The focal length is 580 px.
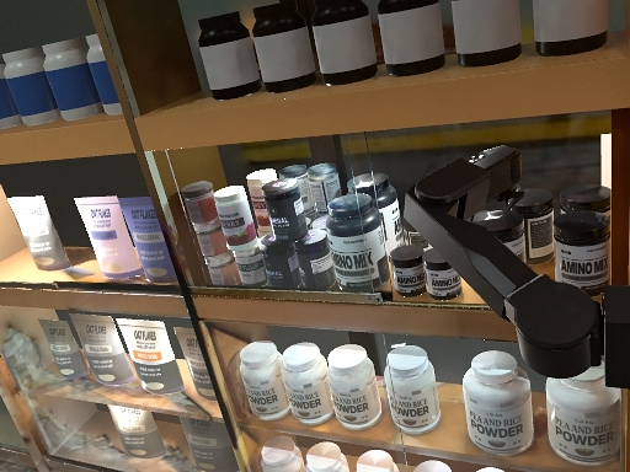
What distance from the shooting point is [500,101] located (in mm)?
1212

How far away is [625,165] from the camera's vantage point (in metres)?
1.211

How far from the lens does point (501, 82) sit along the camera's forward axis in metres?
1.195

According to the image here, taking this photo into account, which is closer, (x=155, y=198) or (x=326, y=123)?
(x=326, y=123)

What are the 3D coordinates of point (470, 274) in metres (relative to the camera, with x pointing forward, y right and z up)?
(1.049, 0.279, -0.070)

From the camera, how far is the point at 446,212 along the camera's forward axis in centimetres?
113.2

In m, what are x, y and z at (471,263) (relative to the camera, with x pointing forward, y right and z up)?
(1.036, 0.278, -0.049)

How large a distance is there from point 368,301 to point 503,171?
0.507 meters

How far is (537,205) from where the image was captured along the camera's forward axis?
1504 millimetres

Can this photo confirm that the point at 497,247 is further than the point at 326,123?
No

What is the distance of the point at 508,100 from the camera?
3.951 feet

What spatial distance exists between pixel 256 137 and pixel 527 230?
747 mm

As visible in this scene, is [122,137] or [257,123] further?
[122,137]

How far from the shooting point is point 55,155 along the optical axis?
70.89 inches

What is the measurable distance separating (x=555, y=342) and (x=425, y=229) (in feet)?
1.189

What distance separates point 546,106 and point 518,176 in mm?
188

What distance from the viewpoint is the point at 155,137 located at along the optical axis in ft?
5.295
